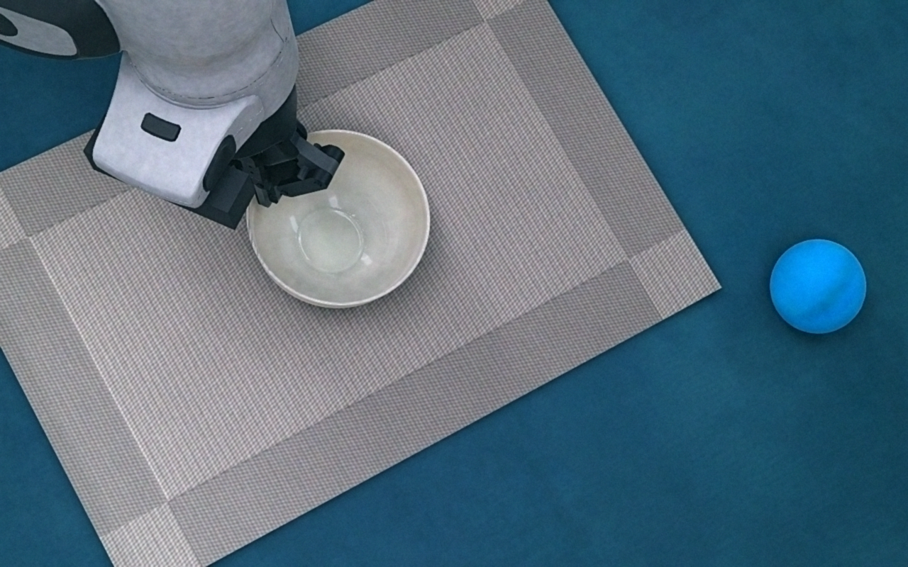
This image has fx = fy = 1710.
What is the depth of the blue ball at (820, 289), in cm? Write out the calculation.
True span ≈ 6.4 cm
Edge pixels: (784, 253), (851, 320)
Span in pixels = sqrt((851 - 784)^2 + (320 - 253)^2) = 95 px
Depth = focal length * true span / span in pixels = 1710 * 6.4 / 95 = 115.2 cm
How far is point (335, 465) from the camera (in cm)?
111.9
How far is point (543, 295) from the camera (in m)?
1.170
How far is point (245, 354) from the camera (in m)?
1.131
